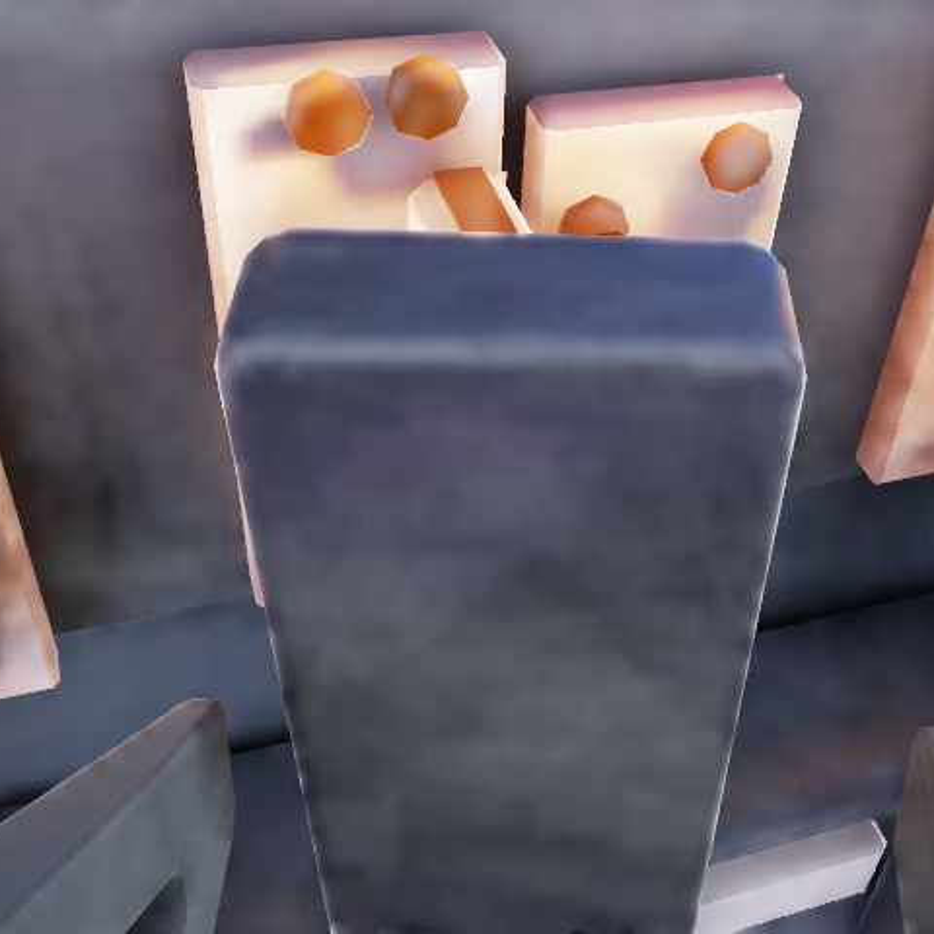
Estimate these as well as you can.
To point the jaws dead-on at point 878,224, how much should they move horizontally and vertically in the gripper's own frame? In gripper coordinates, pointing the fingers straight at point 878,224 calls for a shift of 3.1 cm right and 3.8 cm up.
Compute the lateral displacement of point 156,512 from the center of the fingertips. 3.9 cm left to line up with point 156,512.
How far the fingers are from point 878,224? 6.1 cm in a straight line.
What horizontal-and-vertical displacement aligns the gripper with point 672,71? The move is 0.9 cm right and 5.5 cm up.
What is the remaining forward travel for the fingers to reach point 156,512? About 1.7 cm.
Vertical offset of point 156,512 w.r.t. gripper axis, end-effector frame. Roughly 1.6 cm up.
